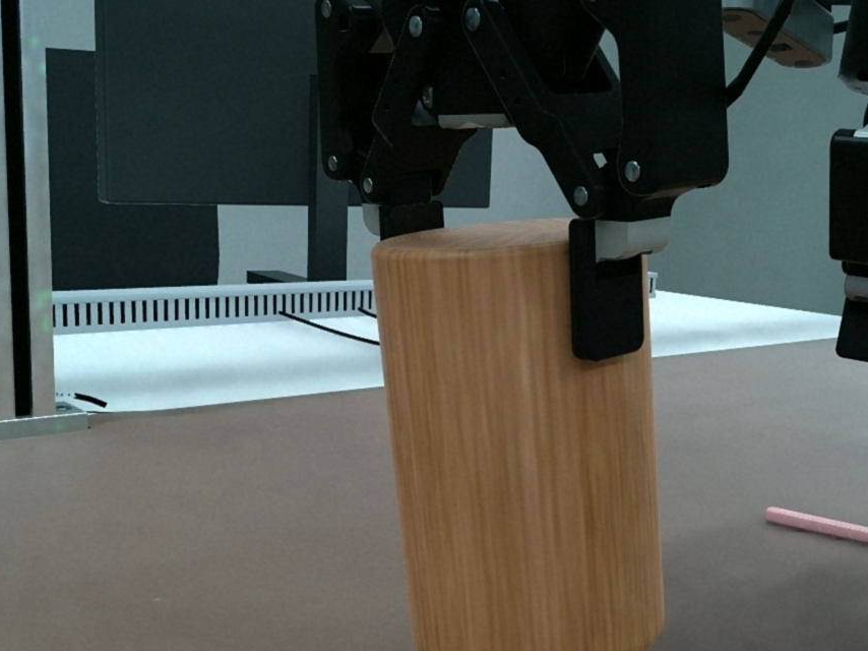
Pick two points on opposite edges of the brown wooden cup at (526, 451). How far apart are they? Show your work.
Real size ≈ 7.7 cm
Opposite edges: (393, 466), (655, 438)
Apparent size = √((655 - 393)² + (466 - 438)²) = 263 px
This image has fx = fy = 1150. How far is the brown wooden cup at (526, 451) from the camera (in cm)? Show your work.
Depth = focal length · real size / apparent size = 1150 · 7.7 / 263 = 33.7 cm
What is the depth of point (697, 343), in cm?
135.1
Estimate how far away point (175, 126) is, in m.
1.393
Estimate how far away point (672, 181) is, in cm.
27.5
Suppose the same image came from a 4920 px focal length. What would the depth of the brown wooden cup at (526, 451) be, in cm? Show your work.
Depth = focal length · real size / apparent size = 4920 · 7.7 / 263 = 144.0 cm
